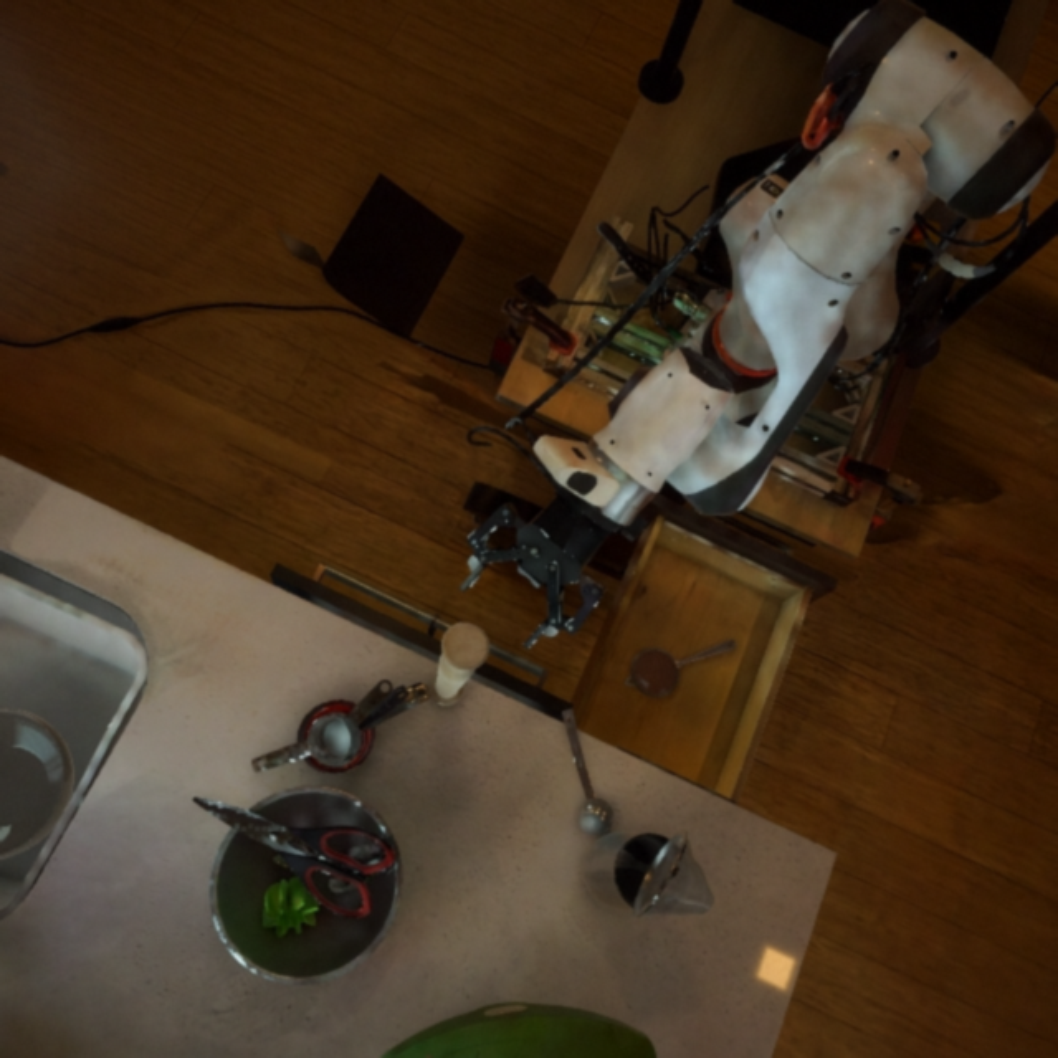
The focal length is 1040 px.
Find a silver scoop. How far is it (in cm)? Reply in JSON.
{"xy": [602, 815], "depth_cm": 121.3}
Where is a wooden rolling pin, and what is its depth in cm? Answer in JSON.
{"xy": [465, 637], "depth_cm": 98.7}
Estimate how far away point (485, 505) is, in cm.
211.9
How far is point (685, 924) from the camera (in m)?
1.213
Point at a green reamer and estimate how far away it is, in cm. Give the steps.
Pixel: (291, 905)
Edge pixels: (284, 879), (293, 927)
Span in pixels = sqrt((293 - 284)^2 + (927 - 879)^2) = 49 px
True span: about 5.1 cm
Distance from the camera = focal length * true span / span in pixels = 1040 * 5.1 / 49 = 108.2 cm
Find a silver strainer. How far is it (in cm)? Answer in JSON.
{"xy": [667, 896], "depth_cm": 99.5}
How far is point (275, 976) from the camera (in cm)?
106.1
